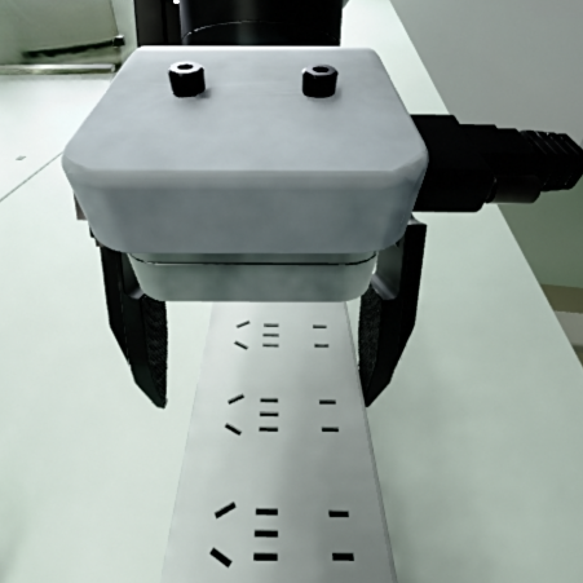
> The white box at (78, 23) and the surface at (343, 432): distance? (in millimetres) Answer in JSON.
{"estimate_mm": 851}
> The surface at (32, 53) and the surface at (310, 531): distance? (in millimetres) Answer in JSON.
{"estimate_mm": 917}
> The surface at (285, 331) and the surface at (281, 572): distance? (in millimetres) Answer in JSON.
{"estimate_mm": 92}
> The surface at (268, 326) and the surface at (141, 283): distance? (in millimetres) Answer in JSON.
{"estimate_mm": 119}
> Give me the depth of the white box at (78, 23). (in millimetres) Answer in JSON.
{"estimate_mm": 661}
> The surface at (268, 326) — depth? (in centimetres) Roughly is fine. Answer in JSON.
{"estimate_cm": 18}
